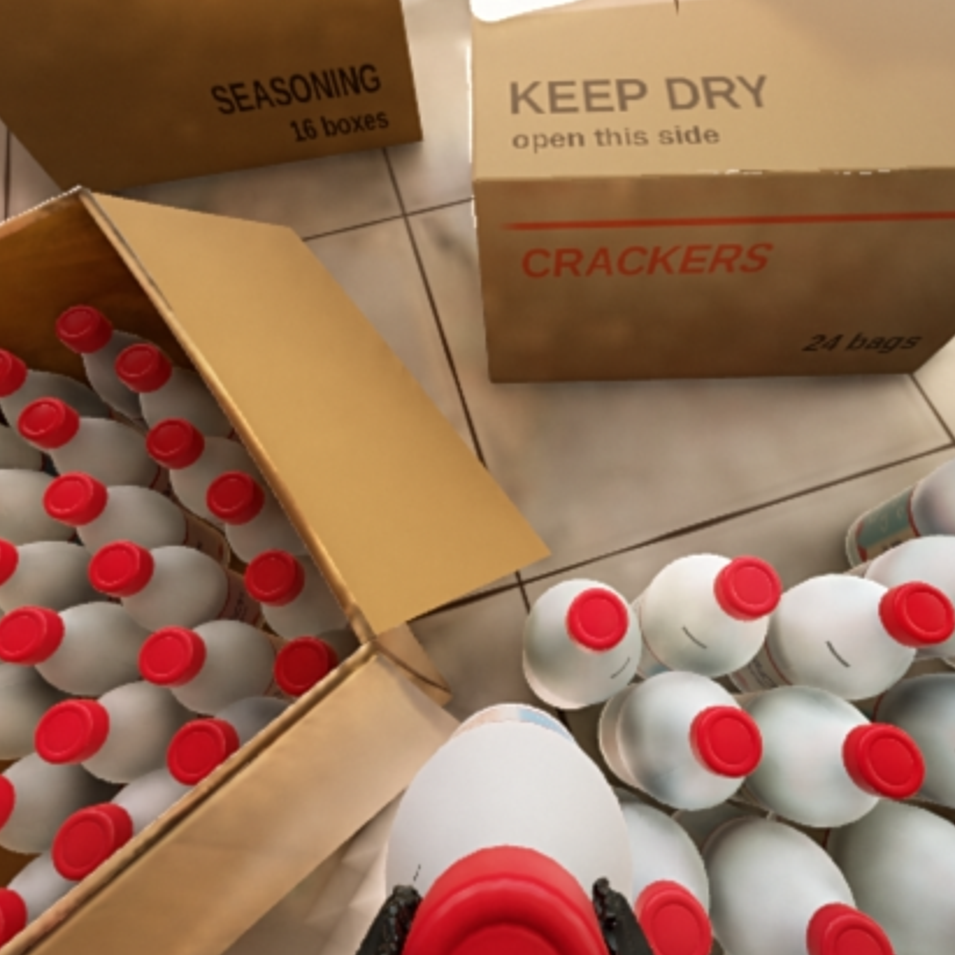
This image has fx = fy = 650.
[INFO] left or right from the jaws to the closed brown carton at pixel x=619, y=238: Right.
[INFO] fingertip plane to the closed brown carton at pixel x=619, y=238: 37.0 centimetres.
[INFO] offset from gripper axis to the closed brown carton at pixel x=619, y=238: Right 6.9 centimetres, up 7.6 centimetres.
